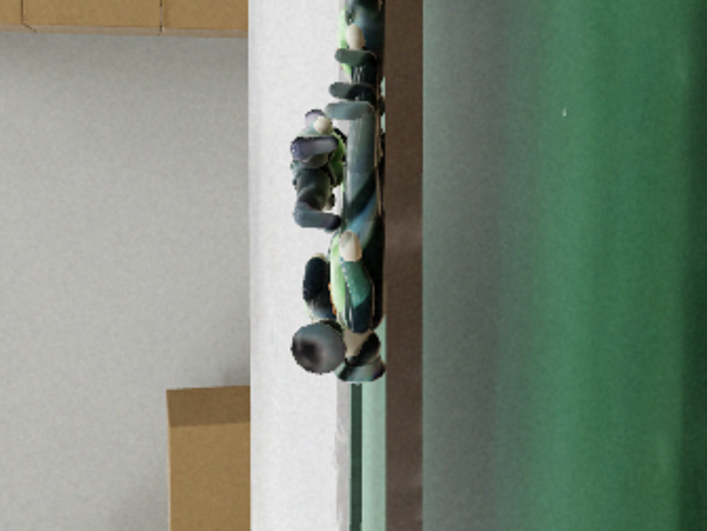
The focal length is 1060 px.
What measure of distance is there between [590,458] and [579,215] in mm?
49

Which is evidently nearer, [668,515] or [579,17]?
[668,515]

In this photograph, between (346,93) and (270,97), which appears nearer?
(346,93)

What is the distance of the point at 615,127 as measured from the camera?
7.77 inches

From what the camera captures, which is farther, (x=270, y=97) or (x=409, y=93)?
(x=270, y=97)

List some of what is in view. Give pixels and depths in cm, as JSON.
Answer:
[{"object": "toy figurine", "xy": [310, 207], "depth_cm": 12.1}]

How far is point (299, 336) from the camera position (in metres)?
0.126

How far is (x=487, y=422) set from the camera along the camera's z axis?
0.920 ft

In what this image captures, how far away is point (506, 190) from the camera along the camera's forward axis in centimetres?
26.0

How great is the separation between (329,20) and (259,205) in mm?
325

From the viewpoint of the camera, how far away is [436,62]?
1.048 ft

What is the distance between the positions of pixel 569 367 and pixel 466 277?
0.248 feet

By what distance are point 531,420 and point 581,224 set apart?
5.5 centimetres

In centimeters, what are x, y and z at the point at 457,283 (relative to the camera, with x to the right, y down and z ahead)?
(3.0, 0.5, 30.4)

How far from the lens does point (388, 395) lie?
2.94 inches

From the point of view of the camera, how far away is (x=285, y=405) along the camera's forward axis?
2.182ft

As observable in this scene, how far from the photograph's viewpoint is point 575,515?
22.3 centimetres

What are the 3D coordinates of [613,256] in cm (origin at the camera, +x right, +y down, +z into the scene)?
(5.0, -0.2, 20.0)
